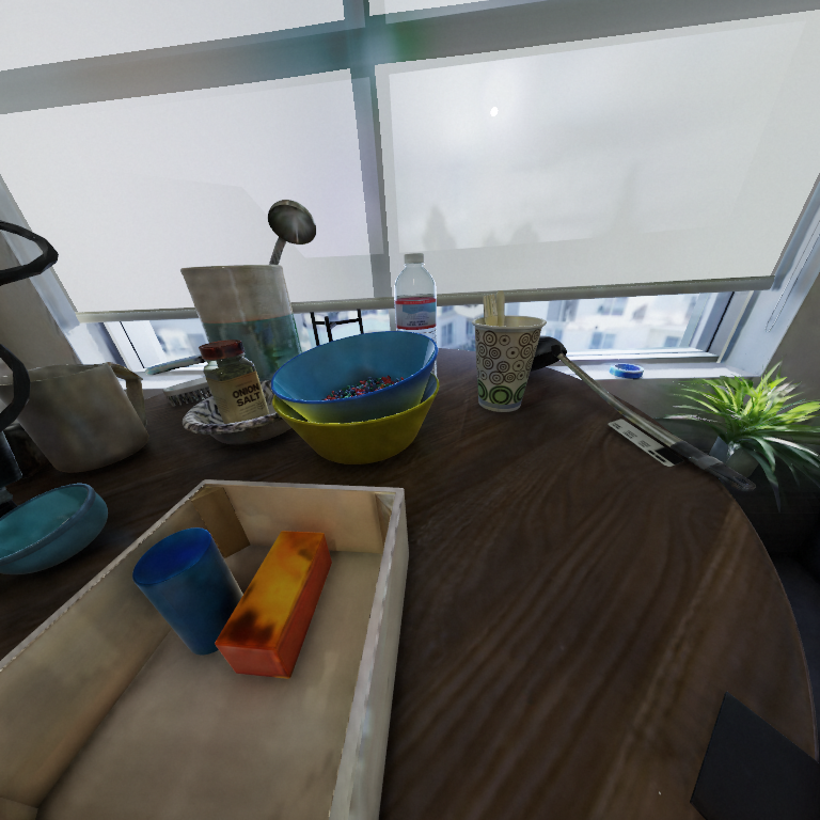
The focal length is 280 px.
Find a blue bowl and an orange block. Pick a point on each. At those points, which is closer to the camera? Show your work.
Blue bowl: pixel (330, 365), depth: about 35.6 cm
Orange block: pixel (247, 645), depth: about 11.9 cm
Comparison: 11.9 < 35.6
Closer to the camera: orange block
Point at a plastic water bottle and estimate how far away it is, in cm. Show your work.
Position in the image: (415, 288)
Opposite edges: (395, 303), (436, 303)
Size in the image = 436 - 395 = 41 px
Physical size: about 6.1 cm
Distance = focal length * physical size / size in the image = 280 * 6.1 / 41 = 41.7 cm
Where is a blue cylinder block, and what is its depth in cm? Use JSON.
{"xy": [188, 572], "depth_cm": 12.0}
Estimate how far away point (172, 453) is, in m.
0.320
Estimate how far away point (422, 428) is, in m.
0.343
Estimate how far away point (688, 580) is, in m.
0.168
